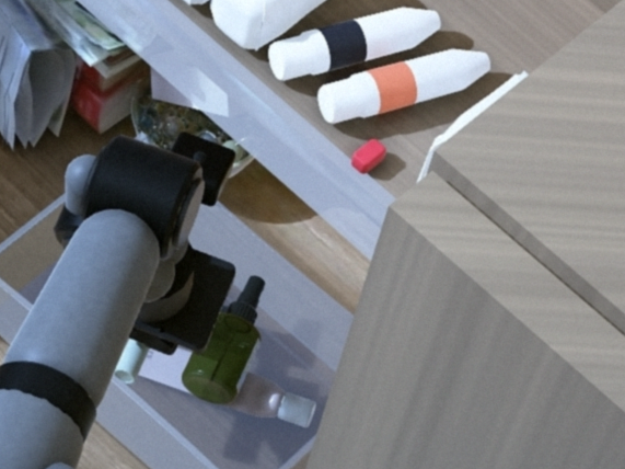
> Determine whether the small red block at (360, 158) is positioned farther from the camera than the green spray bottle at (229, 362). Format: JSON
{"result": false}
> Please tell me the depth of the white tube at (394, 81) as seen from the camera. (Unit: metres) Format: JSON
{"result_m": 1.47}
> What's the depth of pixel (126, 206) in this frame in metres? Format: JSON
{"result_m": 1.46}
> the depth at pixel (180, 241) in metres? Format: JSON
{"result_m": 1.48}
